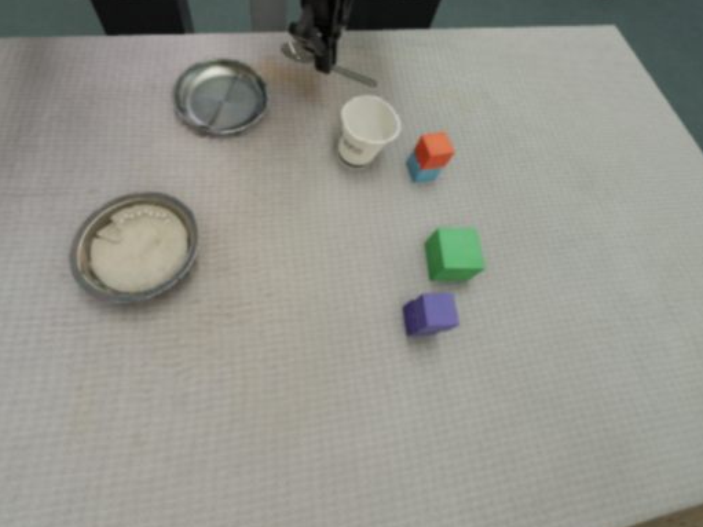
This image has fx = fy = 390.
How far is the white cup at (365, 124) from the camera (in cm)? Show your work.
Physical size ≈ 9.8 cm
Opposite edges: (337, 153), (387, 103)
Size in pixels = √((387 - 337)² + (153 - 103)²) = 71 px
Depth = focal length · physical size / size in pixels = 390 · 9.8 / 71 = 53.8 cm
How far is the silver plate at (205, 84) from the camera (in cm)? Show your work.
Physical size ≈ 14.0 cm
Opposite edges: (172, 95), (269, 95)
Size in pixels = 269 - 172 = 97 px
Depth = focal length · physical size / size in pixels = 390 · 14.0 / 97 = 56.3 cm
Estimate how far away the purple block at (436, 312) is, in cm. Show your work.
Physical size ≈ 4.5 cm
Opposite edges: (414, 312), (456, 312)
Size in pixels = 456 - 414 = 42 px
Depth = focal length · physical size / size in pixels = 390 · 4.5 / 42 = 41.8 cm
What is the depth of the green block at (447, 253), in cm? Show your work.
Physical size ≈ 6.8 cm
Opposite edges: (426, 253), (482, 253)
Size in pixels = 482 - 426 = 56 px
Depth = focal length · physical size / size in pixels = 390 · 6.8 / 56 = 47.4 cm
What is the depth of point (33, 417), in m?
0.393
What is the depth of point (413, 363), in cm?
45.7
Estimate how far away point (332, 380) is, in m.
0.439
